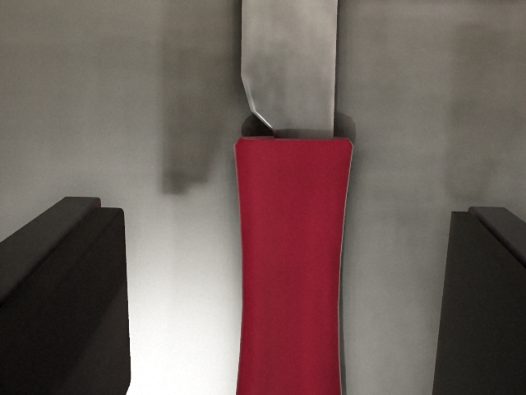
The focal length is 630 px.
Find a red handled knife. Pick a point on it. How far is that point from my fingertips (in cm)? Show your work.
Where the fingertips would meet: at (281, 301), depth ≈ 7.5 cm
Red handled knife: at (298, 299), depth ≈ 9.8 cm
Ahead = object depth − fingertip depth = 9.8 − 7.5 = 2.3 cm
Right of the fingertips ≈ 0.3 cm
Down from the fingertips ≈ 0.4 cm
Distance = √(ahead² + right² + down²) = √(2.3² + 0.3² + 0.4²) = 2.4 cm
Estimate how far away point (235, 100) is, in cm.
9.8
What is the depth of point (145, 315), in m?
0.106
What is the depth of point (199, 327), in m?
0.106
